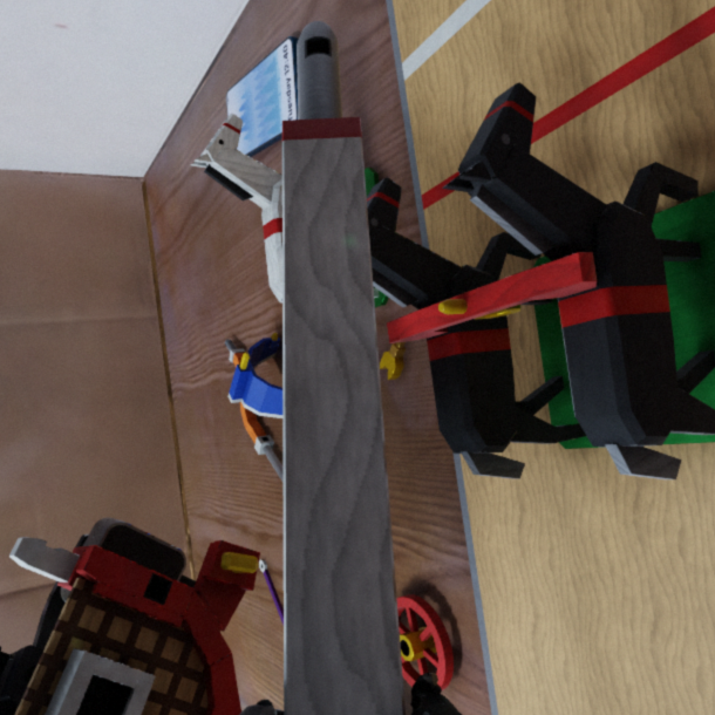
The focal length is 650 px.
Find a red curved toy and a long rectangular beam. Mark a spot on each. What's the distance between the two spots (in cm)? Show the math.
Red curved toy: at (212, 583), depth: about 20.4 cm
Long rectangular beam: at (331, 544), depth: about 9.6 cm
Gap in the image plane: about 4.6 cm
Depth gap = 20.4 - 9.6 = 10.8 cm
Straight-line distance = sqrt(gap in the image plane^2 + depth gap^2) = sqrt(4.6^2 + 10.8^2) = 11.7 cm
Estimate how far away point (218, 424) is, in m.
0.86
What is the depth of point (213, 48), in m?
0.72
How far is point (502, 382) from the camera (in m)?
0.31
